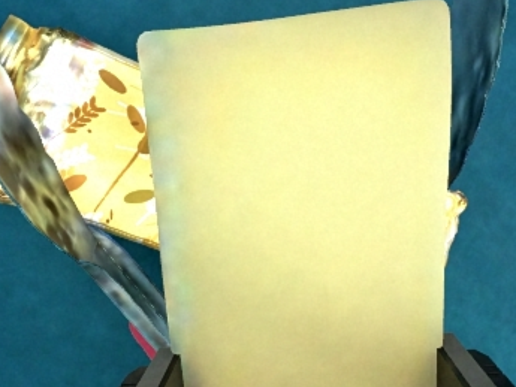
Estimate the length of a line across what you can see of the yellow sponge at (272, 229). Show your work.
Actual size ~ 6.8 cm
Edges: (158, 242), (445, 210)
Apparent size = sqrt((445 - 158)**2 + (242 - 210)**2) = 289 px
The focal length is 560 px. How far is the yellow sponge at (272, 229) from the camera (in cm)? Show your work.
Distance = focal length * actual size / apparent size = 560 * 6.8 / 289 = 13.2 cm
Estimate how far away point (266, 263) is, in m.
0.133
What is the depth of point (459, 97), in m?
0.160
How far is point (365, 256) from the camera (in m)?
0.131
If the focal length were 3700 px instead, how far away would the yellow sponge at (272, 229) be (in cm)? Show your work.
Distance = focal length * actual size / apparent size = 3700 * 6.8 / 289 = 87.1 cm
